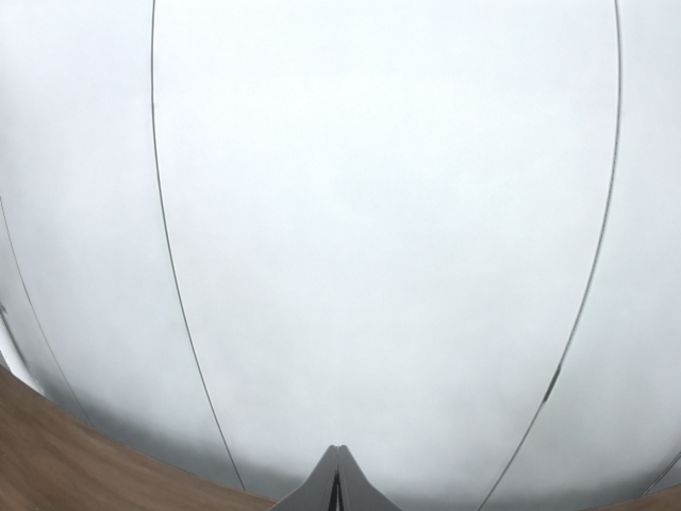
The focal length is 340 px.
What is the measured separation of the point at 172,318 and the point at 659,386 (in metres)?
0.594

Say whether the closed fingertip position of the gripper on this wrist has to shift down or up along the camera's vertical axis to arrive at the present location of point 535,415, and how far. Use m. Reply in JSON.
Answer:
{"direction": "down", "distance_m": 0.101}

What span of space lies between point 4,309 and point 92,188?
0.536m

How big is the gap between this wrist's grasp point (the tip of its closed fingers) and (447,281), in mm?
186

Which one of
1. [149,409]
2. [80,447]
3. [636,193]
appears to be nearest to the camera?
[636,193]

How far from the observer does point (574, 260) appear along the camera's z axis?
225 mm

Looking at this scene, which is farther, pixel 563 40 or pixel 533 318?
pixel 533 318

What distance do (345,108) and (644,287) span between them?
305 millimetres

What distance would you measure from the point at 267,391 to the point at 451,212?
28.3 centimetres

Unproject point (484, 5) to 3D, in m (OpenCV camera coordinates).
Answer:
(0.101, -0.175, 0.176)

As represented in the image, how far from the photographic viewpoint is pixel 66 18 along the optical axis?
0.758 feet

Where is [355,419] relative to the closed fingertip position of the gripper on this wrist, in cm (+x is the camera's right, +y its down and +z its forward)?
(1.8, 11.5, 24.2)

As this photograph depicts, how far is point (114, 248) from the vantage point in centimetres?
33.6

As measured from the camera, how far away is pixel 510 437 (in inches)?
11.99

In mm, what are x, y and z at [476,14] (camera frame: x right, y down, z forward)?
(95, -168, 180)

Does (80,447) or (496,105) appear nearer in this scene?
(496,105)

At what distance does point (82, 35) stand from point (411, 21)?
0.350 meters

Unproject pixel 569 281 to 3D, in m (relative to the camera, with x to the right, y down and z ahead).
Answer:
(0.188, 0.021, 0.232)

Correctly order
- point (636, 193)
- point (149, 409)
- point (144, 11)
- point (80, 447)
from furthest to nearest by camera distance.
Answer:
point (149, 409), point (80, 447), point (144, 11), point (636, 193)

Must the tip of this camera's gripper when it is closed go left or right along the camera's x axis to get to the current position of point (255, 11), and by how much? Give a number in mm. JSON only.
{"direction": "left", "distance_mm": 66}

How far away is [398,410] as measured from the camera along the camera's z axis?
0.325 metres

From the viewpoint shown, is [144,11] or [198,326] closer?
[144,11]

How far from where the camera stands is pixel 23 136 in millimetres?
300

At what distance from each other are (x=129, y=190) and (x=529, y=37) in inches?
15.21

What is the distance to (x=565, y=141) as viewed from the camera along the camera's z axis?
0.646 feet

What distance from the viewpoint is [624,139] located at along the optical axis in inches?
7.10

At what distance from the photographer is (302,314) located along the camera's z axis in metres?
0.307
